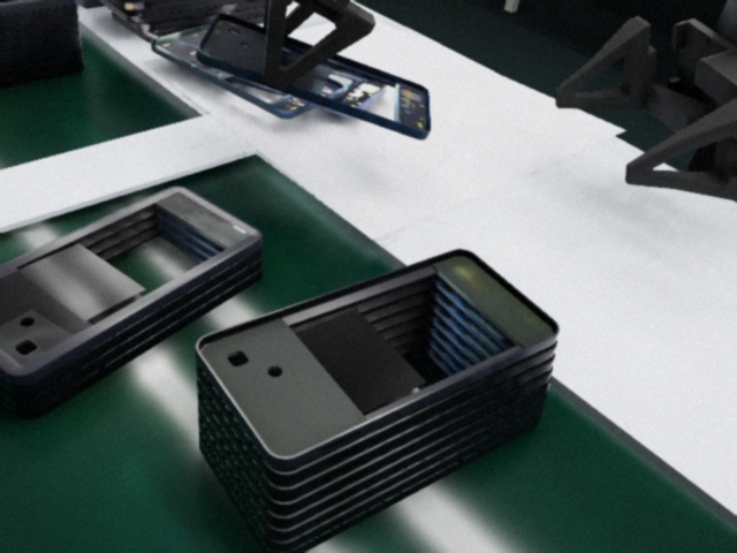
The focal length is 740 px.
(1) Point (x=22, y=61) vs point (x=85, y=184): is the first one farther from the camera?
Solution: yes
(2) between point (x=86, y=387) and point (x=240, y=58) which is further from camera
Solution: point (x=240, y=58)
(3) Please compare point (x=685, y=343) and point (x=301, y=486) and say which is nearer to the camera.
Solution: point (x=301, y=486)
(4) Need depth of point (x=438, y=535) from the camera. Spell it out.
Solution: thirty-three centimetres
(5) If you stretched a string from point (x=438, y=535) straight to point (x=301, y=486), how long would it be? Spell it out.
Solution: eight centimetres
